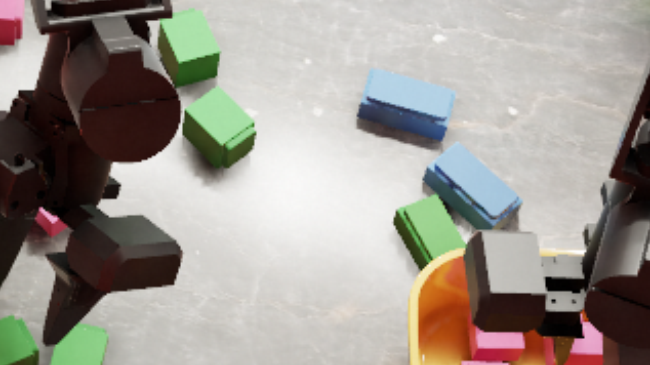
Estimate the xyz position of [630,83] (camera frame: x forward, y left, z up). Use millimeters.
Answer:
(1443, -226, 73)

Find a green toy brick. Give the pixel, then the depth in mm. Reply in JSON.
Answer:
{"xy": [224, 140], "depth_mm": 1331}

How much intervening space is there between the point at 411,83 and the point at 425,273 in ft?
0.60

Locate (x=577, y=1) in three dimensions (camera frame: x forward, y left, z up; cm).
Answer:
(147.6, -19.0, 13.7)

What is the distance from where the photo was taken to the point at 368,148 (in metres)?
1.38

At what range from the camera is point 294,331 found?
1297mm

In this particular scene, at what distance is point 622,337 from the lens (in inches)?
40.84

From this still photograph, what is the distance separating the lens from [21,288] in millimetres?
1286

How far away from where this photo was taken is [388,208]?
1357 mm

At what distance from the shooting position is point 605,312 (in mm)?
1027

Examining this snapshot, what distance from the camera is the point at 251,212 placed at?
1.34 metres

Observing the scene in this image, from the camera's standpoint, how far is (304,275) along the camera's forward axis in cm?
132.0
